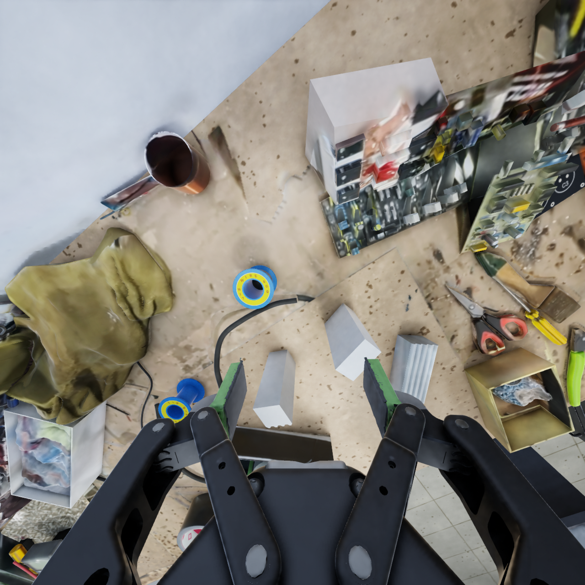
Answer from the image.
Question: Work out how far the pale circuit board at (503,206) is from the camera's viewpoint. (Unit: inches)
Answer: around 8.5 inches

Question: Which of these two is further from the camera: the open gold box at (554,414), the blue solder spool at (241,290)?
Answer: the open gold box

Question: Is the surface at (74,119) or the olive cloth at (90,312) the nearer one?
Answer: the surface at (74,119)

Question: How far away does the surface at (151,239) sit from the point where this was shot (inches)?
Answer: around 11.4 inches

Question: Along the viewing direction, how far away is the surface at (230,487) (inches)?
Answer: around 2.7 inches

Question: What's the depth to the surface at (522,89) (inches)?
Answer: around 6.4 inches

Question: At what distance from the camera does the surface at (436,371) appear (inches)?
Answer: around 12.6 inches

